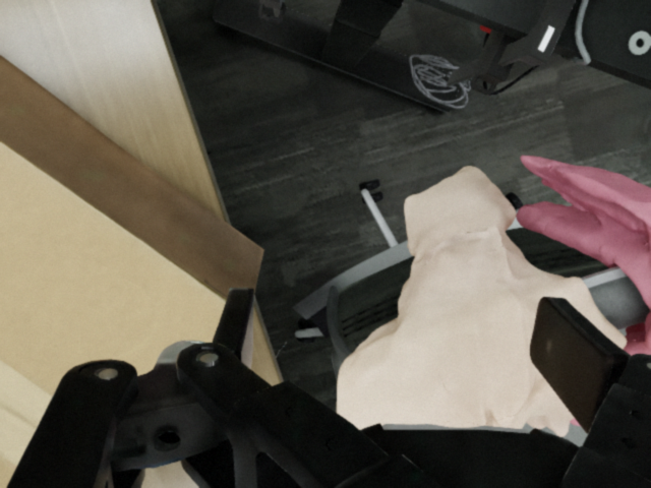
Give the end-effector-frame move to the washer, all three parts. That's 25.5 cm right, 8.8 cm up and 31.6 cm forward.
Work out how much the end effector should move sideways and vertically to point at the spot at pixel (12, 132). You'd go 25.8 cm left and 1.8 cm up.
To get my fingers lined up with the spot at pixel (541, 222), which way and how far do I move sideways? For the spot at pixel (541, 222): 18.2 cm right.
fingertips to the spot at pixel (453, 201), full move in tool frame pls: In the end effector's own frame, reaching the spot at pixel (453, 201) takes a move of 10.4 cm right, 4.3 cm down and 29.0 cm forward.
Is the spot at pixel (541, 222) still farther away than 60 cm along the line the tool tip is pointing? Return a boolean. False
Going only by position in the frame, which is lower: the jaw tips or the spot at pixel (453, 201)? The jaw tips are lower in the frame.
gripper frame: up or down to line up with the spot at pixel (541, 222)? To aim directly at the spot at pixel (541, 222), the end effector must shift, in its own frame, down.
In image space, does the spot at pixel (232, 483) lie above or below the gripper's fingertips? The spot at pixel (232, 483) appears below the gripper's fingertips in the image.
